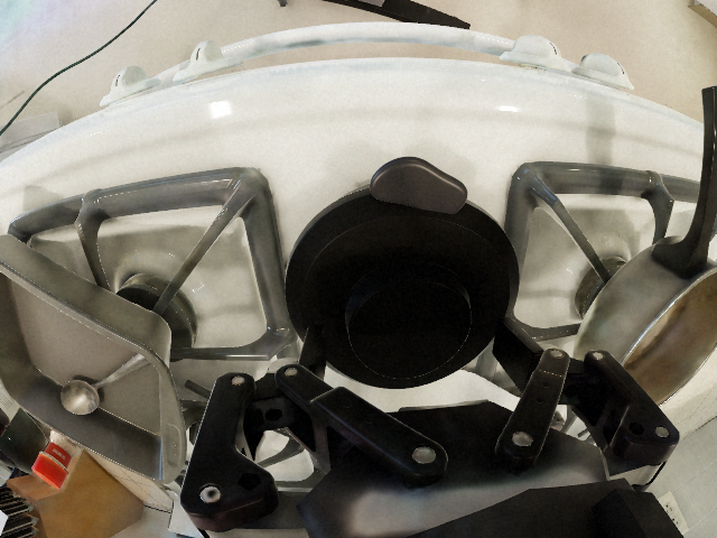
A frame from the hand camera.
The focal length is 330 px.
Input: Report the depth value at the metal spoon at pixel (84,399).
Output: approximately 23.2 centimetres
Input: Of the two, point (676,89) and the burner grate at pixel (141,197), which is closest to the camera?
Output: the burner grate at pixel (141,197)
Input: What's the depth of the white curved bar at pixel (439,36) in this frame?
Output: approximately 25.4 centimetres
